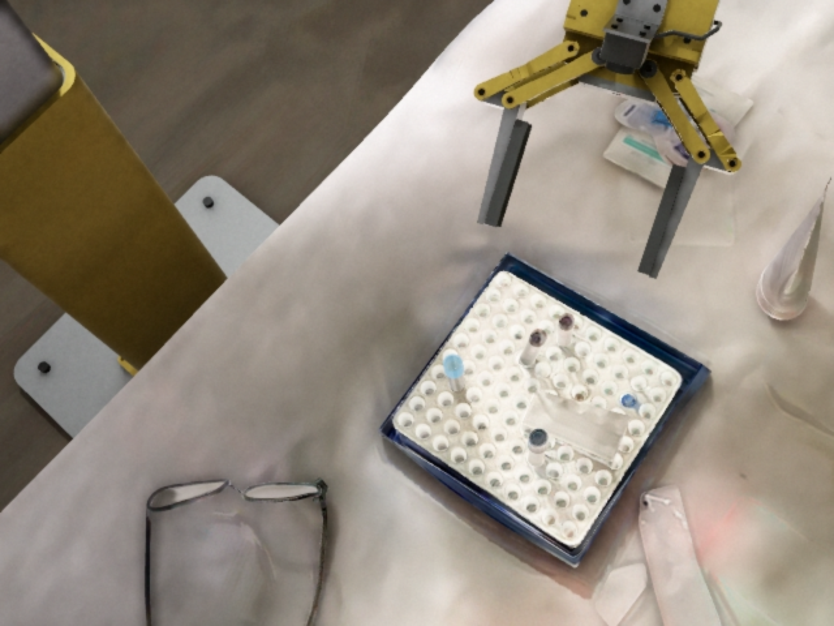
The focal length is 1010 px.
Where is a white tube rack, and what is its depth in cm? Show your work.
Location: (468, 442)
Edge pixels: (444, 345), (630, 463)
Span in the image = √((630 - 444)² + (463 - 345)²) = 220 px
Real span ≈ 16.7 cm
Distance from the camera = focal length × real span / span in the image = 1010 × 16.7 / 220 = 76.7 cm
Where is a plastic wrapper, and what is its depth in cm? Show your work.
Location: (676, 560)
Edge pixels: (649, 569), (695, 554)
Span in the image = √((695 - 649)² + (569 - 554)²) = 48 px
Real span ≈ 3.5 cm
Distance from the camera = focal length × real span / span in the image = 1010 × 3.5 / 48 = 73.6 cm
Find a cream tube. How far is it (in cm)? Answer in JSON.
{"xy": [785, 269], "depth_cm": 70.4}
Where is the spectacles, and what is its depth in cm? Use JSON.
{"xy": [259, 491], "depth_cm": 76.2}
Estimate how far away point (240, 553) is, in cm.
77.2
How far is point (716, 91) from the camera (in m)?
0.866
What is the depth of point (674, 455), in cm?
76.5
